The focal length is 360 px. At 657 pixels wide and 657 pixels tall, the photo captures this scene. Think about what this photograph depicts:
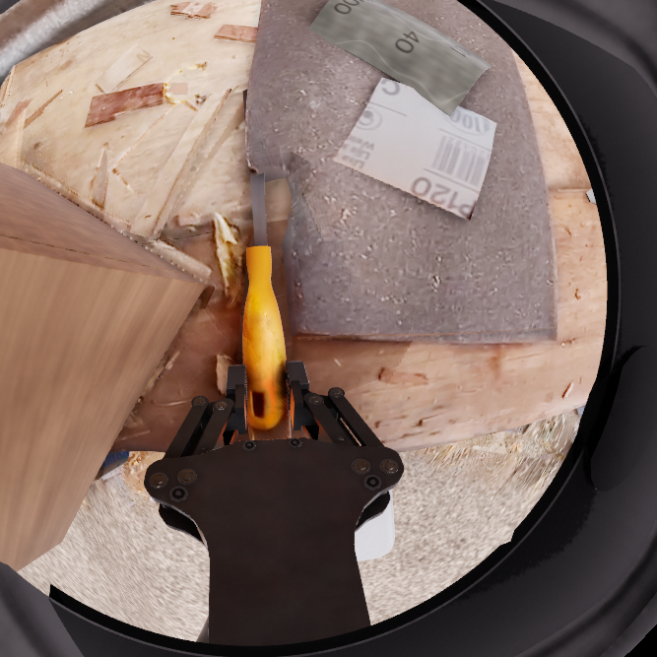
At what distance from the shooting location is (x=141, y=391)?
0.191 m

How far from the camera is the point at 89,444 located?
0.164 meters

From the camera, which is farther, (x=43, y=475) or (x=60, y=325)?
(x=43, y=475)

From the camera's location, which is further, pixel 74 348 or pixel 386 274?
pixel 386 274

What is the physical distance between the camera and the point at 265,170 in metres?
0.180

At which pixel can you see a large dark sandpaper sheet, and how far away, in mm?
(378,250), 181 mm

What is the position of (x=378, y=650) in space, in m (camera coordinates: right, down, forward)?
(0.003, 0.015, 0.012)

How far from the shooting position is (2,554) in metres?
0.121

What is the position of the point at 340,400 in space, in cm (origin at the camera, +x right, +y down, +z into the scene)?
(0.5, 3.1, 15.1)

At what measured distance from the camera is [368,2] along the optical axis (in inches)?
6.63

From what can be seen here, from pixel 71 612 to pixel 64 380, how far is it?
0.146 metres

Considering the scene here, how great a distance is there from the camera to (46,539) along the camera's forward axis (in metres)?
0.171

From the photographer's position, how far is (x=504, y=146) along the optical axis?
181 millimetres

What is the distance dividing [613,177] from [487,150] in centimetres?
20.9

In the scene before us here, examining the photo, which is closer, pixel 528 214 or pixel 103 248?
pixel 103 248

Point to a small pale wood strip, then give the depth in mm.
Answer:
(114,78), 184 mm

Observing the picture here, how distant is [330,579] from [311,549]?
11 millimetres

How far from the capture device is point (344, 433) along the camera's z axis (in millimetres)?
136

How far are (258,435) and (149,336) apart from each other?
0.075m
